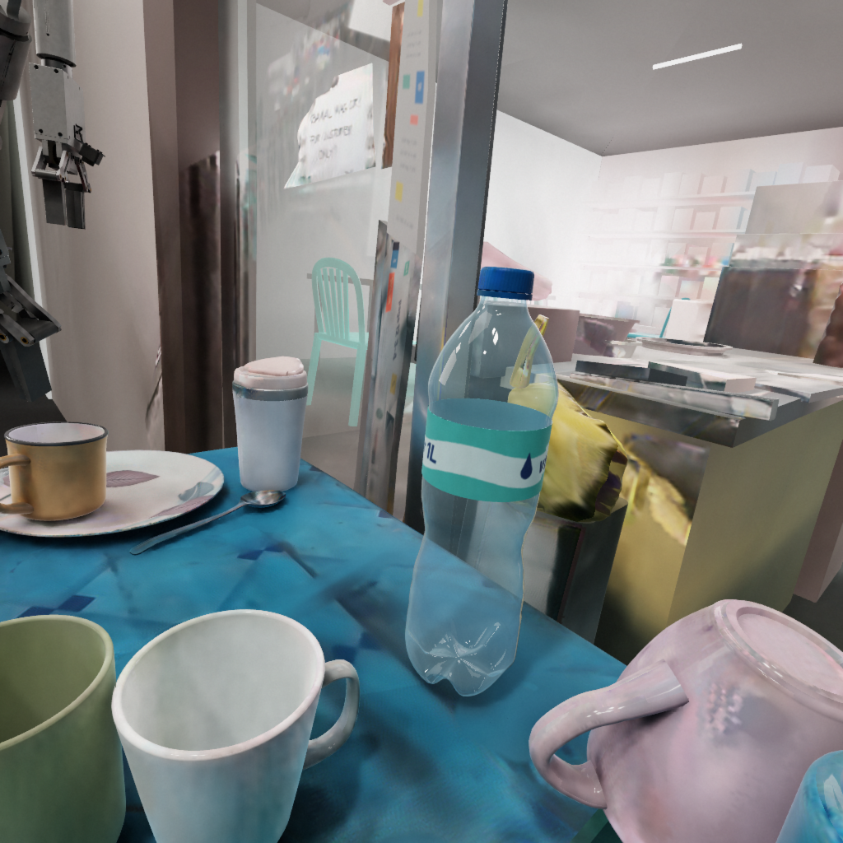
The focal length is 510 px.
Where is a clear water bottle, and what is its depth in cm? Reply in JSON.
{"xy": [455, 631], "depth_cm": 31.5}
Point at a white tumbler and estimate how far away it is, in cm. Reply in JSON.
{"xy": [267, 412], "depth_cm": 58.8}
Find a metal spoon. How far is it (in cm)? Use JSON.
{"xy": [272, 498], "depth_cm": 60.5}
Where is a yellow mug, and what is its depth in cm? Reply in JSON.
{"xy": [47, 491], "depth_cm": 48.4}
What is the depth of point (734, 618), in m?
0.182
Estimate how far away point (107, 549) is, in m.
0.476
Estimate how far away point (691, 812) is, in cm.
16.3
